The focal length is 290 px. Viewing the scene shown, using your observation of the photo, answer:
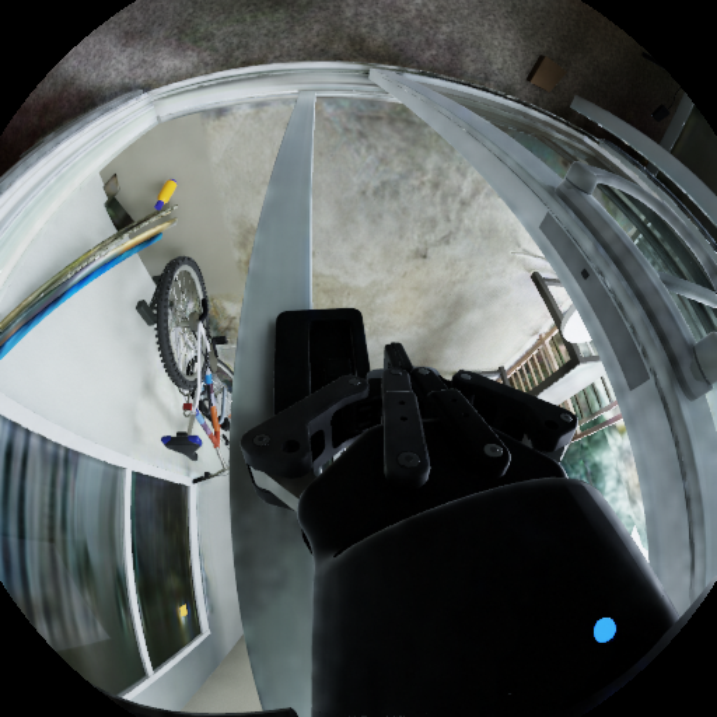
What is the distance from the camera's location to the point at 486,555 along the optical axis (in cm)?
3.0

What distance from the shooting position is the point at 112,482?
2.882 feet

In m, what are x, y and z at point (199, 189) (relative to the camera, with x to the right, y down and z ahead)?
(-0.684, -0.726, 0.973)

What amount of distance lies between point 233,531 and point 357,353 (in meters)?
0.12

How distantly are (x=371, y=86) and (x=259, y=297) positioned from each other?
93.6 cm

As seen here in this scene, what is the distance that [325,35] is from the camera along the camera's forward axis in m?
0.47

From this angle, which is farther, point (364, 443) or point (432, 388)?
point (432, 388)

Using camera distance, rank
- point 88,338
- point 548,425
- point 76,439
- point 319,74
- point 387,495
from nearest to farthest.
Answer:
point 387,495 < point 548,425 < point 319,74 < point 76,439 < point 88,338

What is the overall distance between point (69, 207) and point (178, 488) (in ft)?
5.46

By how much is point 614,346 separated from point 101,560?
1.53 metres

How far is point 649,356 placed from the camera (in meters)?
0.09

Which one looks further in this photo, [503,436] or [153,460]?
[153,460]

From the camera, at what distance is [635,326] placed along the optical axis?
10.2cm

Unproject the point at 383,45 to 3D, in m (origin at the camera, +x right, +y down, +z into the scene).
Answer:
(0.076, -0.967, 0.518)

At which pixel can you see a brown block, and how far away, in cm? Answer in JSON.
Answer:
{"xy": [537, 83], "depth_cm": 55.2}

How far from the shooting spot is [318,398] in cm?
10.7

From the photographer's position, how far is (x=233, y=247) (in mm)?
1292

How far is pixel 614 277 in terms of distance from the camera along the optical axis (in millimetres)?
112
